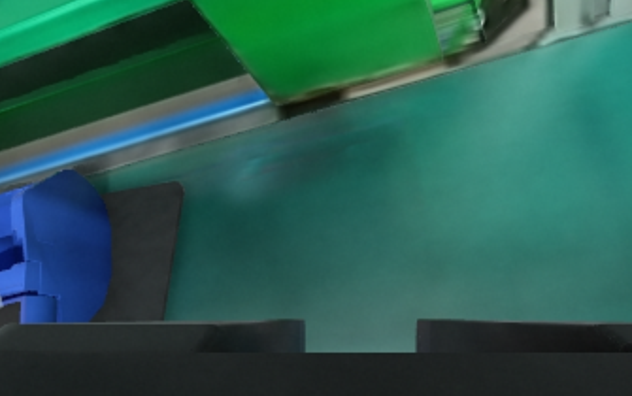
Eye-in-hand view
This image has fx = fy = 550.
Q: How far away does the point at <515, 227> sit from the point where this was shot?
A: 0.220 m
Q: i need the depth for the point at <234, 253>
A: 0.268 m
Q: Judging from the image, how far is the point at <68, 234> from the point at <340, 287>?
A: 0.131 m
Q: Pick the farther one: the point at <110, 55> or the point at <340, 287>.
A: the point at <110, 55>
Q: Which is farther out, the point at <68, 234> or the point at <174, 99>?
A: the point at <174, 99>
